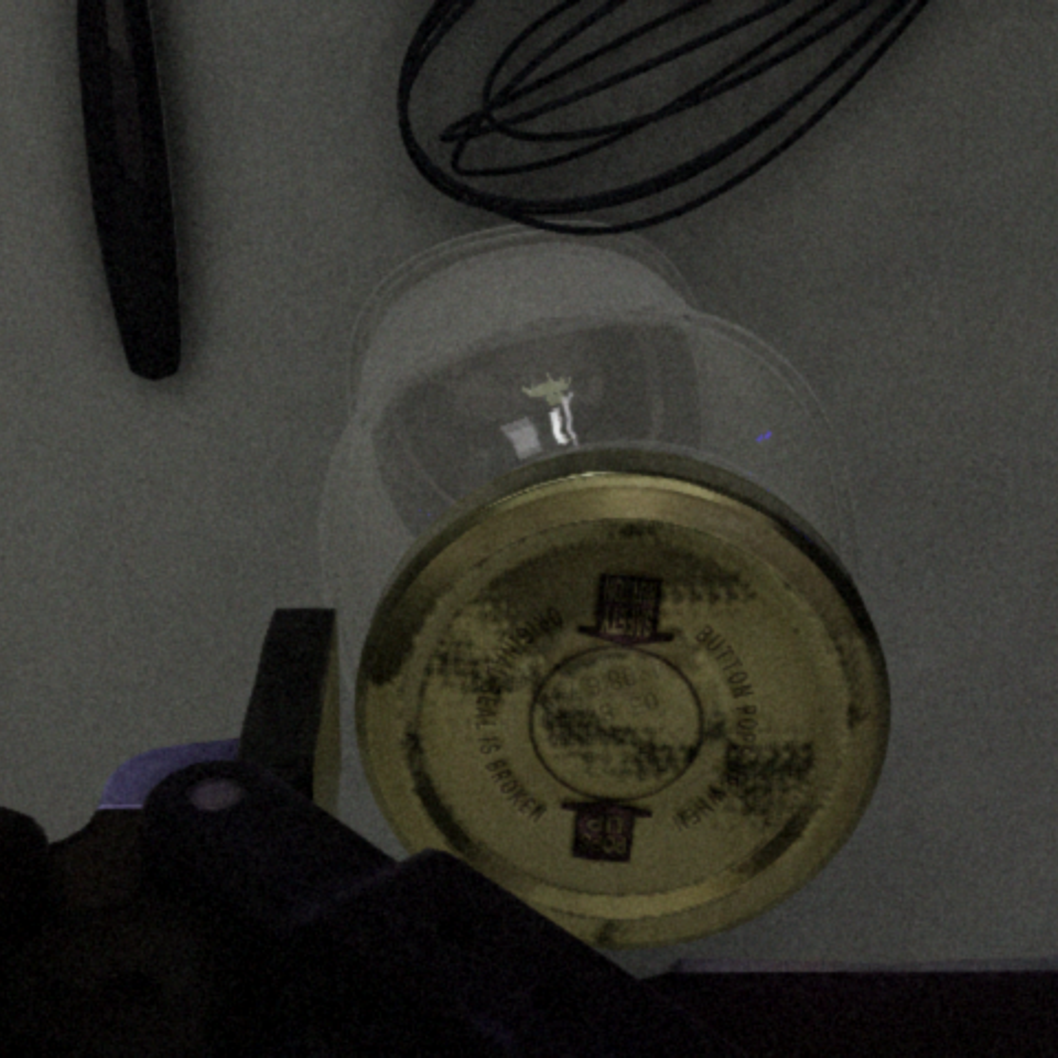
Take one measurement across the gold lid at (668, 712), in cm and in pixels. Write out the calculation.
Physical size ~ 6.6 cm
Opposite edges: (392, 573), (865, 812)
Apparent size = sqrt((865 - 392)**2 + (812 - 573)**2) = 530 px
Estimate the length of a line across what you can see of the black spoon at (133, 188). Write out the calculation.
Physical size ~ 1.8 cm
Opposite edges: (90, 193), (171, 184)
Apparent size = sqrt((171 - 90)**2 + (193 - 184)**2) = 81 px
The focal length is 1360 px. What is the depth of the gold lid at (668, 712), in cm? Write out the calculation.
Depth = focal length * physical size / apparent size = 1360 * 6.6 / 530 = 16.9 cm
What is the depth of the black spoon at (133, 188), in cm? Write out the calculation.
Depth = focal length * physical size / apparent size = 1360 * 1.8 / 81 = 30.2 cm
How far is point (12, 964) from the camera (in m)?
0.102
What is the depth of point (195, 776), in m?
0.113
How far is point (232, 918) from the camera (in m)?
0.100
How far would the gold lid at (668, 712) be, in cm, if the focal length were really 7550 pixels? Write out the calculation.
Depth = focal length * physical size / apparent size = 7550 * 6.6 / 530 = 94.0 cm
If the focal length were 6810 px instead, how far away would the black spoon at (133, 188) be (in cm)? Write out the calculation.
Depth = focal length * physical size / apparent size = 6810 * 1.8 / 81 = 151.3 cm
